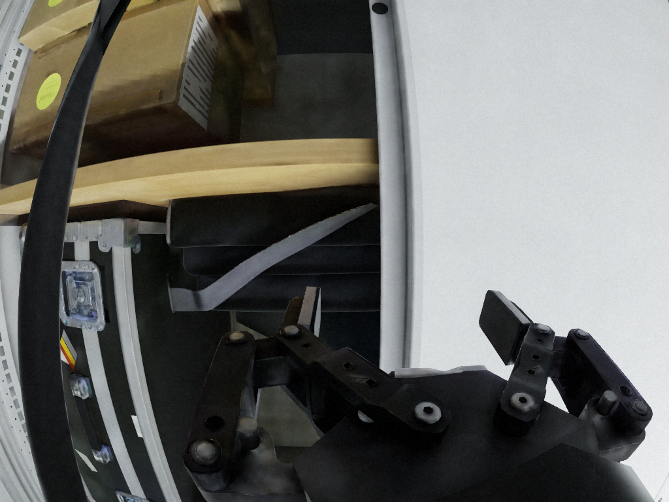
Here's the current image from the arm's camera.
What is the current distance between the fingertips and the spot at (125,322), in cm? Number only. 38
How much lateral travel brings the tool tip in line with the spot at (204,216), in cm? left 22
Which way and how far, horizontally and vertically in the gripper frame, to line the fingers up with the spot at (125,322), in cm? left 32, down 13
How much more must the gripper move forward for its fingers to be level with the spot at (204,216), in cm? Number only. 24
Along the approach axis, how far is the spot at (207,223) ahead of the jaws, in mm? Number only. 233
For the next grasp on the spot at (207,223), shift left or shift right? left
